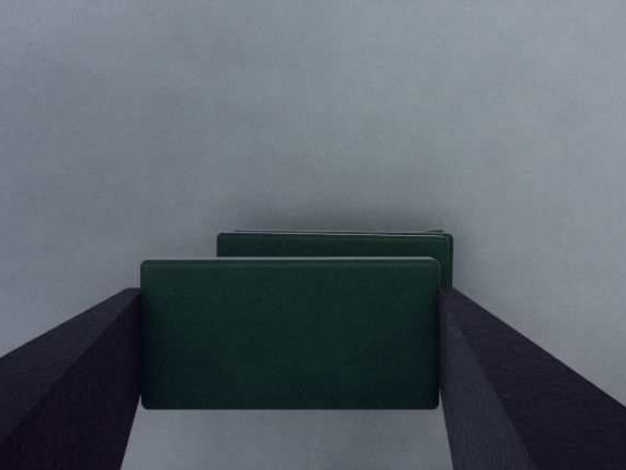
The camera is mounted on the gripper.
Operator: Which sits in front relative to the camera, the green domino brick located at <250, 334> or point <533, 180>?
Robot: green domino brick located at <250, 334>
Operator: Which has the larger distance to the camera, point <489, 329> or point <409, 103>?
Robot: point <409, 103>
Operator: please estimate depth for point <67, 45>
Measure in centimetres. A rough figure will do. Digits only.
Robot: 18
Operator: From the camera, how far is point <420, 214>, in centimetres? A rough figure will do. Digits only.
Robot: 18
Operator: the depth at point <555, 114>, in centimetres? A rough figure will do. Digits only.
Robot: 17
